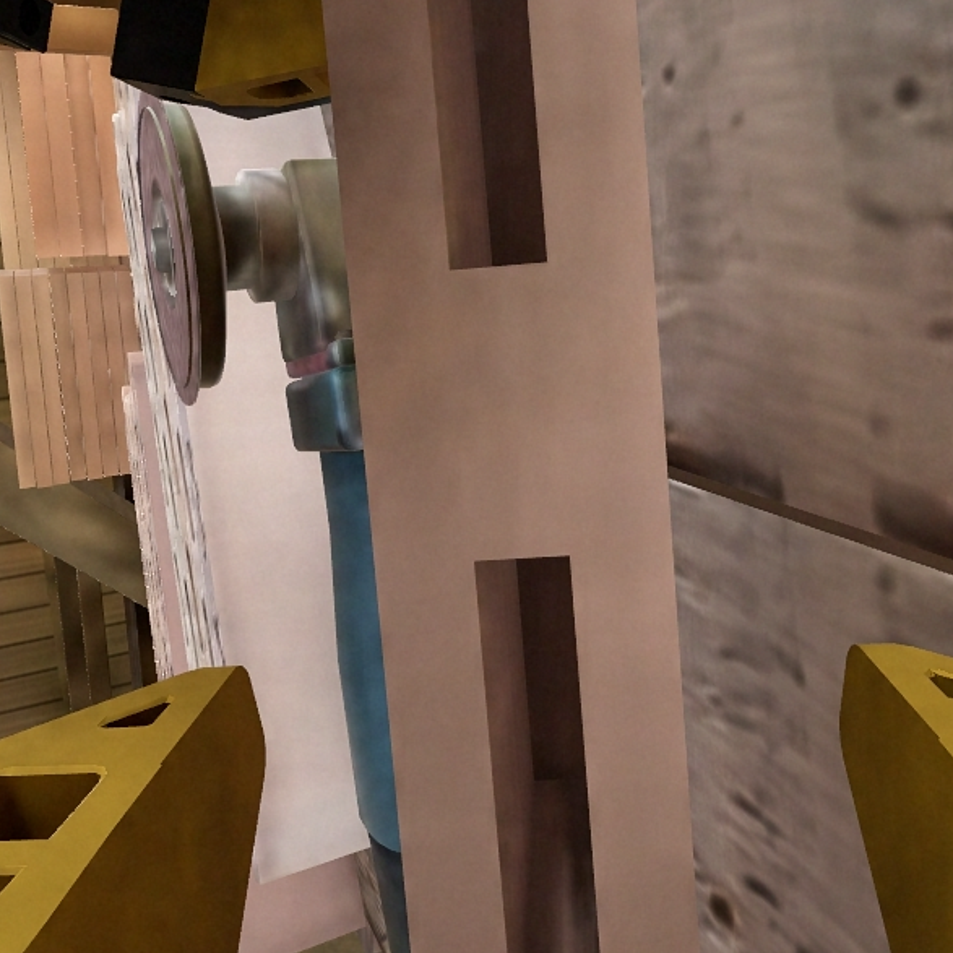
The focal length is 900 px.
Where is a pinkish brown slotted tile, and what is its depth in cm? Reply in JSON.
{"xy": [543, 840], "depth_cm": 10.5}
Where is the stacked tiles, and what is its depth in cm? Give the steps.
Pixel: (96, 383)
Endpoints: (63, 267), (85, 478)
Size in the image = sqrt((85 - 63)^2 + (478 - 267)^2) = 212 px
Real size: about 32.2 cm
Depth = focal length * real size / size in the image = 900 * 32.2 / 212 = 136.7 cm
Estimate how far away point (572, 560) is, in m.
0.07
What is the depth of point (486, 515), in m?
0.07
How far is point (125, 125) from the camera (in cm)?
44.4
